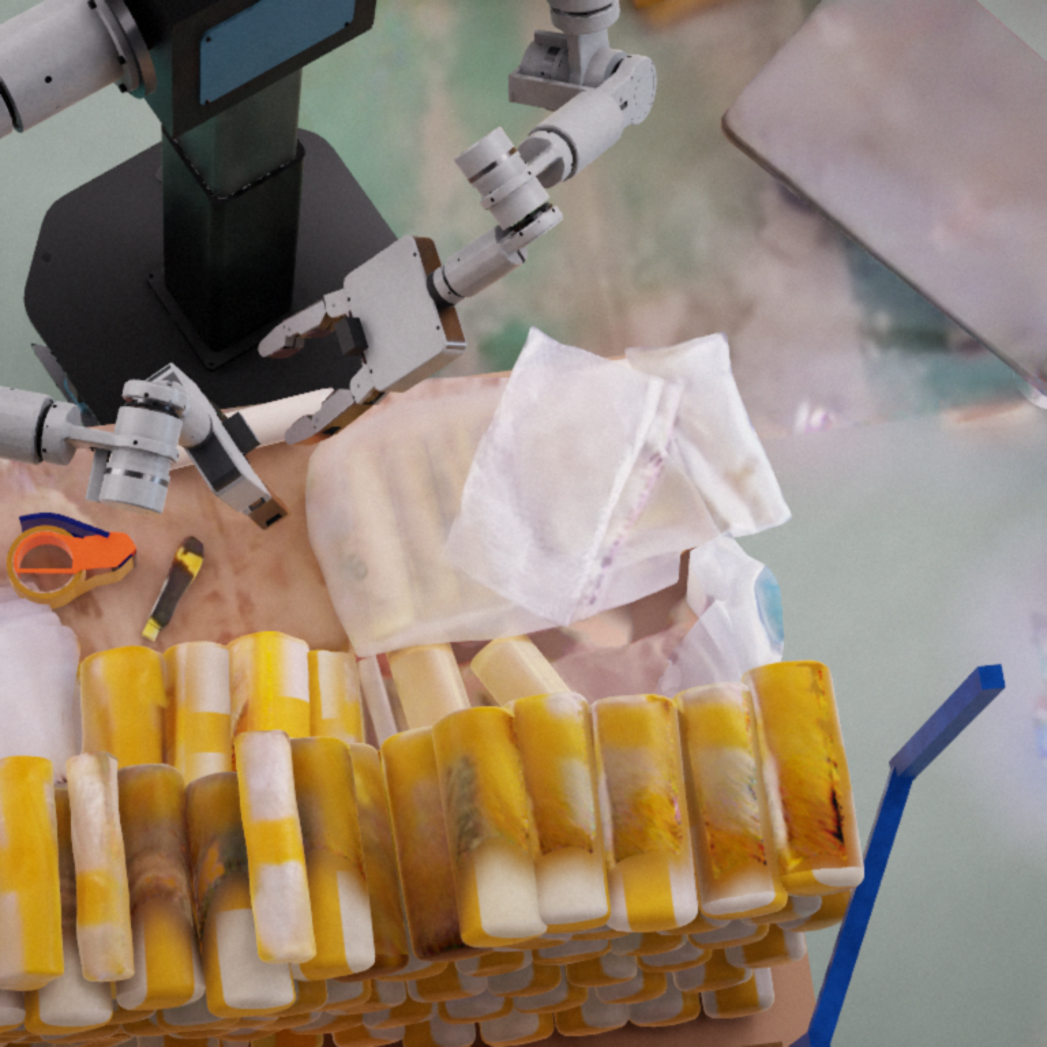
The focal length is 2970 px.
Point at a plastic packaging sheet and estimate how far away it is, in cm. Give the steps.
Pixel: (573, 412)
Edges: (498, 594), (598, 356)
Size in pixels = √((598 - 498)² + (594 - 356)²) = 258 px
Real size ≈ 33.3 cm
Depth = focal length · real size / size in pixels = 2970 · 33.3 / 258 = 383.3 cm
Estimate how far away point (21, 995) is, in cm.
307.1
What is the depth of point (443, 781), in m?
3.196
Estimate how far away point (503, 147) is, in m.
3.356
